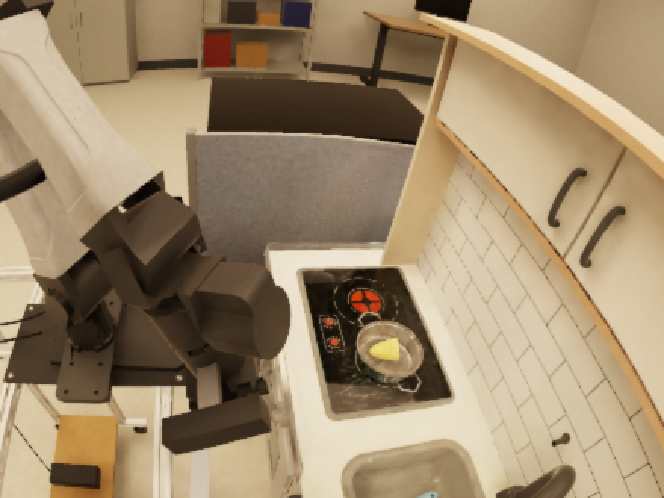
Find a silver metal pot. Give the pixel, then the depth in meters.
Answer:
(415,359), 0.564 meters

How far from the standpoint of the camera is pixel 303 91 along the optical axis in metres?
0.998

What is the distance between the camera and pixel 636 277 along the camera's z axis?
0.825 ft

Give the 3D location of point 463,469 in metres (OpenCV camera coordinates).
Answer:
(0.183, 0.287, 0.461)

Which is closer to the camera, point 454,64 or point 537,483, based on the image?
point 537,483

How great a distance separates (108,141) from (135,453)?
105.7 centimetres

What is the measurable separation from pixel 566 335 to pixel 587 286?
116 mm

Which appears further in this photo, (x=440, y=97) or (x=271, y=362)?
(x=271, y=362)

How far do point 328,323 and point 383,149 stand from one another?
39.2 centimetres

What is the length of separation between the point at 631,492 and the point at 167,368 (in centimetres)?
54.3

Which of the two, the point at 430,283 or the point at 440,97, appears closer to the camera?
the point at 440,97

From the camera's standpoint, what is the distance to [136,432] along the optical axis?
0.998m

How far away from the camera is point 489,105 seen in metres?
0.426

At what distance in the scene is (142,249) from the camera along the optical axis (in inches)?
10.18

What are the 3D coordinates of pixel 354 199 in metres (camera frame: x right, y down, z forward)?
(0.049, -0.107, 0.865)

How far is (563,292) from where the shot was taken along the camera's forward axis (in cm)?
40.0

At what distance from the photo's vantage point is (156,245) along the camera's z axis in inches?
10.50

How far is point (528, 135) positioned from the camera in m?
0.369
